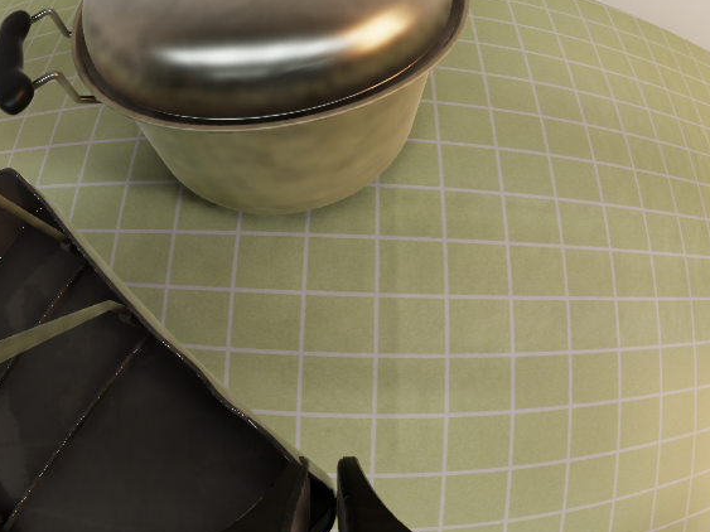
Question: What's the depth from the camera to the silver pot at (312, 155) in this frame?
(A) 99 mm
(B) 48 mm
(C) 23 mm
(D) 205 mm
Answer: D

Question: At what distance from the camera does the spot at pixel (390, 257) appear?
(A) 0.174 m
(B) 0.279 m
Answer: B

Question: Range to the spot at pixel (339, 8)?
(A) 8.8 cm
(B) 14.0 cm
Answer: B

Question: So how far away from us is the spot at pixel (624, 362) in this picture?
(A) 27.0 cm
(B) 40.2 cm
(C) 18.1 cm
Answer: A

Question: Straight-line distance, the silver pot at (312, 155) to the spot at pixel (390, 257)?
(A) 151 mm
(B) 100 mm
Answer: B

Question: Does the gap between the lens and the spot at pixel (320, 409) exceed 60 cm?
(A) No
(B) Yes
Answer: A

